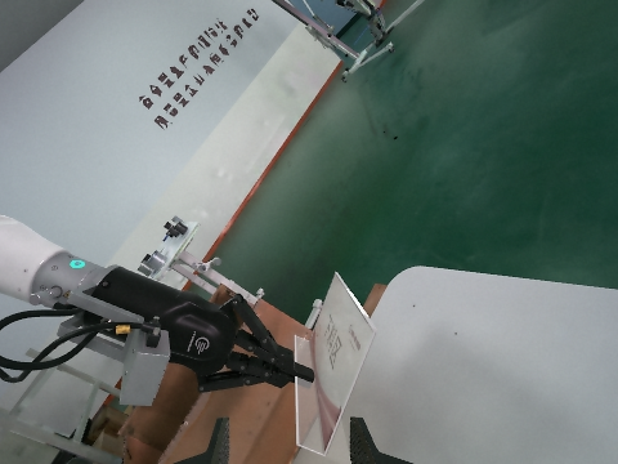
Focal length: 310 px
(1) At what distance from the camera does point column 426, row 397 appear?
Solution: 44cm
(2) Distance to point column 62, row 339 exceeds distance to point column 357, row 437 by how much?
Solution: 10cm
(3) Which is closer to where the photo was taken from, point column 383, row 251 or point column 607, row 139?
Solution: Point column 607, row 139
(4) Tell me the distance from the viewpoint to point column 371, row 300.
Solution: 147cm
(5) What distance separates point column 616, row 94 from the camera?
Solution: 145cm
(6) distance from point column 371, row 300 to point column 616, row 94?
Solution: 133cm
